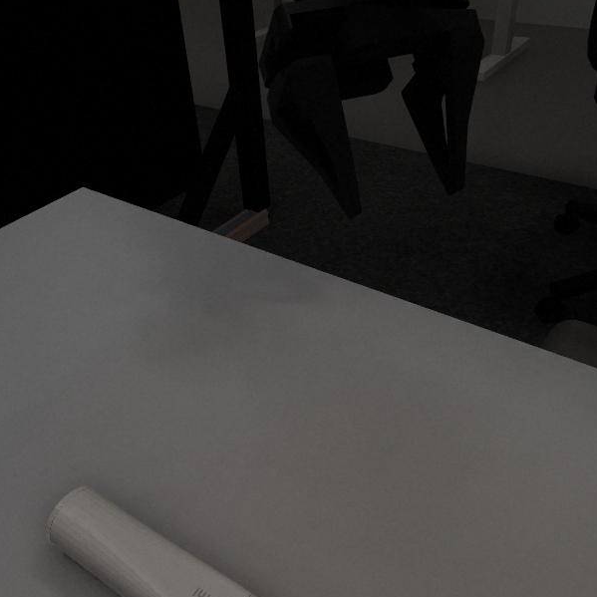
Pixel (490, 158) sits 189.5 centimeters from the camera.
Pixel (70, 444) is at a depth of 26.4 centimeters.
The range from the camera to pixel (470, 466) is 24.3 centimeters.
